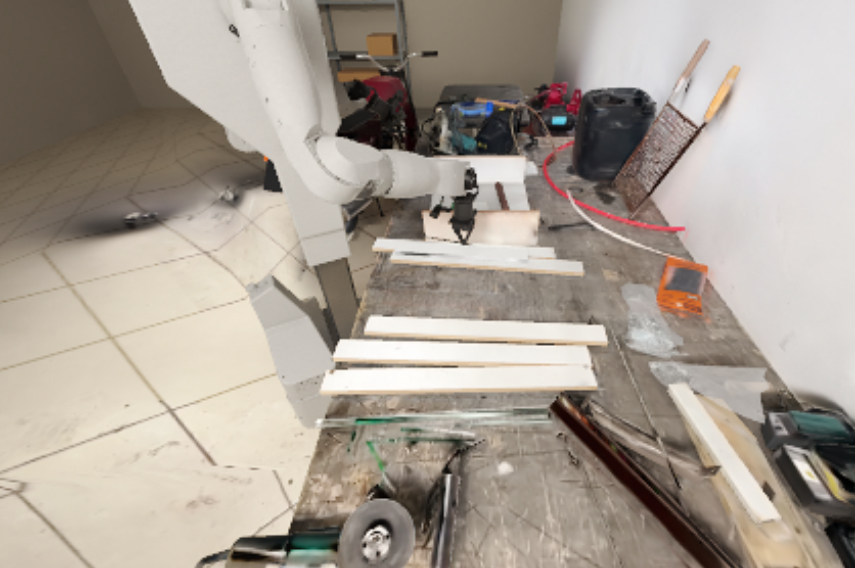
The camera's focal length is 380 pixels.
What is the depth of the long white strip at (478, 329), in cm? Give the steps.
Real span ≈ 64.4 cm
Endpoints: (366, 325), (605, 335)
Apparent span = √((605 - 366)² + (335 - 325)²) = 239 px
Distance = focal length · real span / apparent span = 380 · 64.4 / 239 = 102.4 cm
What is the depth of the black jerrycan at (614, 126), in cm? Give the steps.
Real span ≈ 41.6 cm
Endpoints: (614, 87), (614, 179)
Apparent span = 179 - 87 = 92 px
Distance = focal length · real span / apparent span = 380 · 41.6 / 92 = 171.8 cm
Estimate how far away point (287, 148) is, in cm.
69.8
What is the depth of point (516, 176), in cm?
171.8
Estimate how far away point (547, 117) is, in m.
2.651
